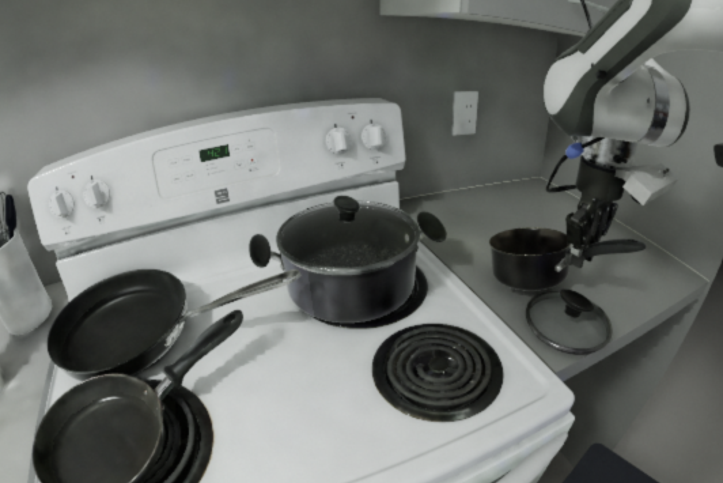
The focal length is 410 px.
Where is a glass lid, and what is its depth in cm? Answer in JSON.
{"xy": [362, 246], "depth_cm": 58.1}
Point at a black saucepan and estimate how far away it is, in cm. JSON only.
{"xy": [538, 265], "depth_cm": 63.5}
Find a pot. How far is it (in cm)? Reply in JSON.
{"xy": [375, 287], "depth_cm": 59.1}
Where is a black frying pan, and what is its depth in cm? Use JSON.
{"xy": [122, 317], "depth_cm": 62.7}
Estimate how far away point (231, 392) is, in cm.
52.9
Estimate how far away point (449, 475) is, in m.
0.443
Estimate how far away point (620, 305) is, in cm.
67.1
